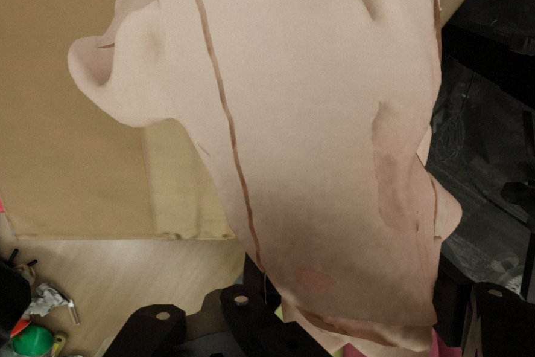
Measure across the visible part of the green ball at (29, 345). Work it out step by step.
True span: about 6.4 cm
Edge pixels: (20, 355), (46, 329)
Span in pixels = sqrt((46 - 20)^2 + (355 - 329)^2) = 37 px
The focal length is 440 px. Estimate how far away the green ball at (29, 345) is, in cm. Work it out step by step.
Depth = focal length * true span / span in pixels = 440 * 6.4 / 37 = 76.1 cm
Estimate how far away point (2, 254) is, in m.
0.745
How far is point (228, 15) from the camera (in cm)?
11.6
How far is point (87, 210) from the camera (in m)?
0.394
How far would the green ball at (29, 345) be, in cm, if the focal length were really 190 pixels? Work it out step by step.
Depth = focal length * true span / span in pixels = 190 * 6.4 / 37 = 32.9 cm
